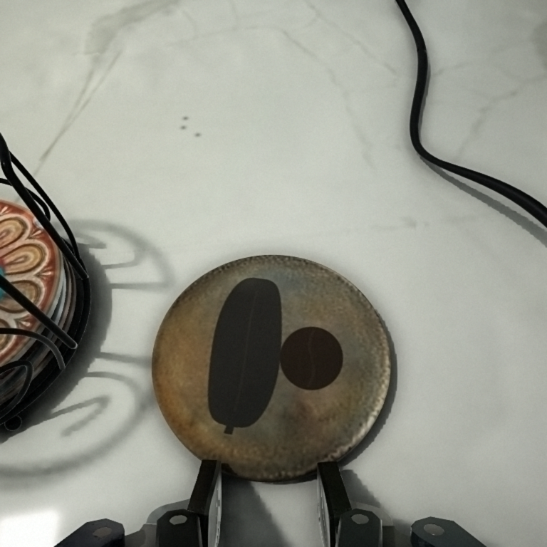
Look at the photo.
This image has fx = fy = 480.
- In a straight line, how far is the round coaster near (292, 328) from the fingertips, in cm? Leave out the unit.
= 6.4
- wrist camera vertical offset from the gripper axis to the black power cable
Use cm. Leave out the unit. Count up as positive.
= 11.3
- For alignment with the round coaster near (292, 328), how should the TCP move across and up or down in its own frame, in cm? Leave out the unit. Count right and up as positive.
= (1.0, 5.3)
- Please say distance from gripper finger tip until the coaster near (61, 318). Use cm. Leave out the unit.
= 11.0
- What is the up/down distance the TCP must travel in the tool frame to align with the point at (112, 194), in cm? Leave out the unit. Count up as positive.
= 11.7
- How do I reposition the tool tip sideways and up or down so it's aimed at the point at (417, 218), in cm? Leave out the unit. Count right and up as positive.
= (7.7, 10.4)
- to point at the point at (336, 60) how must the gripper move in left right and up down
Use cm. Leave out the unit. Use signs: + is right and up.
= (4.5, 21.6)
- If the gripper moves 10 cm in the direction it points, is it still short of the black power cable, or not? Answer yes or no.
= no
